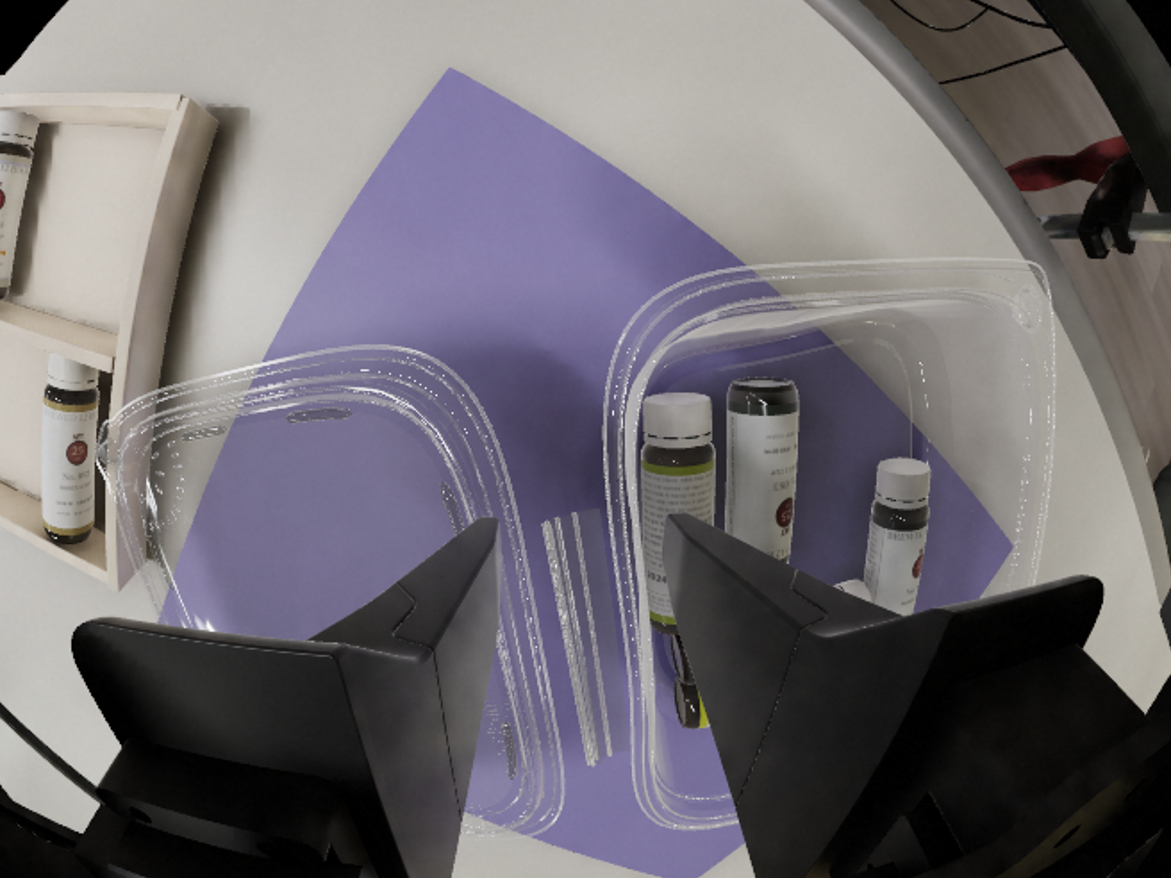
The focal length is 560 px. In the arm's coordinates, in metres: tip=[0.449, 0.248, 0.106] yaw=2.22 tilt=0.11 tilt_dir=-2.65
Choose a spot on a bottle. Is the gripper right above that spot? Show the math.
Bottle: pixel (772, 461)
Going straight down, the gripper lands at: (556, 444)
Offset right in the picture ~ 0.066 m
Offset up in the picture ~ 0.000 m
Picture right, in the arm's axes = (cos(yaw), sin(yaw)) = (cos(2.22), sin(2.22)) = (-0.605, 0.797)
Picture up, in the arm's axes = (-sin(yaw), cos(yaw)) = (-0.797, -0.605)
Move = offset right * picture right + offset up * picture up = 0.066 * (-0.605, 0.797) + 0.000 * (-0.797, -0.605) = (-0.040, 0.053) m
Goal = tip + move = (0.449, 0.248) + (-0.040, 0.053) = (0.409, 0.301) m
Length of the move = sqrt((-0.040)**2 + 0.053**2) = 0.066 m
Lined up (within 0.02 m)? 0.066 >= 0.02, so no
